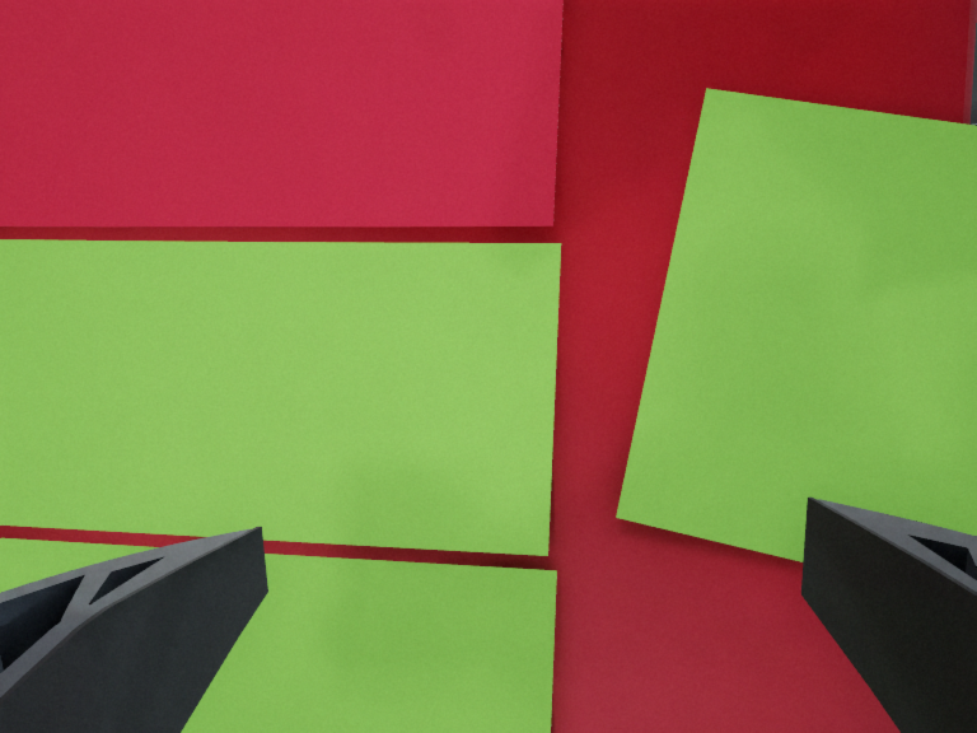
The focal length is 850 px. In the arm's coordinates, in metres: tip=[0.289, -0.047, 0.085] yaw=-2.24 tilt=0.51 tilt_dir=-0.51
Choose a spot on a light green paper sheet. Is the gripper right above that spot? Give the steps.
Light green paper sheet: at (234, 414)
Going straight down, the gripper lands at: (553, 561)
Offset right in the image ≈ -0.076 m
Offset up in the image ≈ 0.037 m
Image right, in the arm's axes = (cos(yaw), sin(yaw)) = (cos(-2.24), sin(-2.24)) = (-0.620, -0.784)
Image up, in the arm's axes = (-sin(yaw), cos(yaw)) = (0.784, -0.620)
Move = offset right · image right + offset up · image up = -0.076 · (-0.620, -0.784) + 0.037 · (0.784, -0.620) = (0.076, 0.037) m
New position = tip + move = (0.289, -0.047) + (0.076, 0.037) = (0.365, -0.010) m
Length of the move = √(0.076² + 0.037²) = 0.085 m
Lined up (within 0.02 m)? 0.085 ≥ 0.02, so no
